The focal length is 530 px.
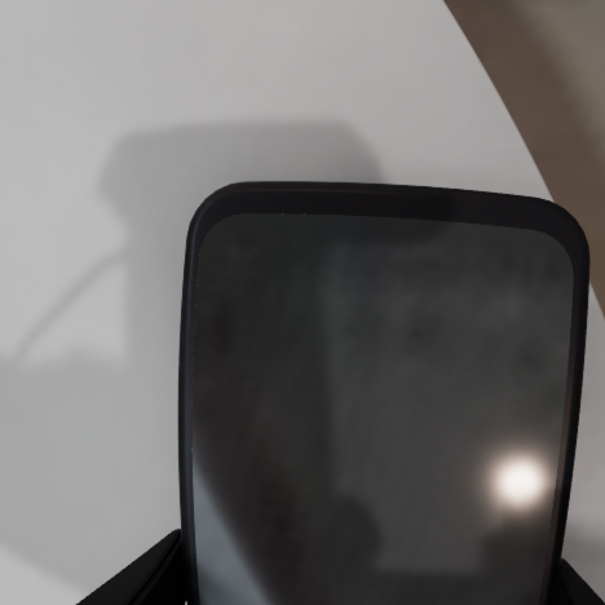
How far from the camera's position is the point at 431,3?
0.147 m

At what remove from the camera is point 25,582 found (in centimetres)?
16.2

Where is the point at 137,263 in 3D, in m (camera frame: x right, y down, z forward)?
(-0.050, -0.013, 0.157)

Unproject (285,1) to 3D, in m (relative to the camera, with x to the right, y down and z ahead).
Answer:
(-0.010, -0.096, 0.154)

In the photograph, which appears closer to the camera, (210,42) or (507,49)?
(210,42)

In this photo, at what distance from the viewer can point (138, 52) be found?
161mm

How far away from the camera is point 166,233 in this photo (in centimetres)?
15.6

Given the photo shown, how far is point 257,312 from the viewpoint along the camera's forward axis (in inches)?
3.76

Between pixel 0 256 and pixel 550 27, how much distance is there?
1.030 m

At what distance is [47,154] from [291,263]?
0.391 feet

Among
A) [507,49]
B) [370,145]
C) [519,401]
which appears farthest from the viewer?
[507,49]

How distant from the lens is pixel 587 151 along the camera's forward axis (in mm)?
841

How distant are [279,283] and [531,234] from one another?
1.79 inches

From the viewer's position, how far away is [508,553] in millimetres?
84

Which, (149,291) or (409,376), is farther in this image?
(149,291)

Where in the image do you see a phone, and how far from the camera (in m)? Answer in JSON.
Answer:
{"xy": [389, 560], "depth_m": 0.088}

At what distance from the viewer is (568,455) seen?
0.084 metres
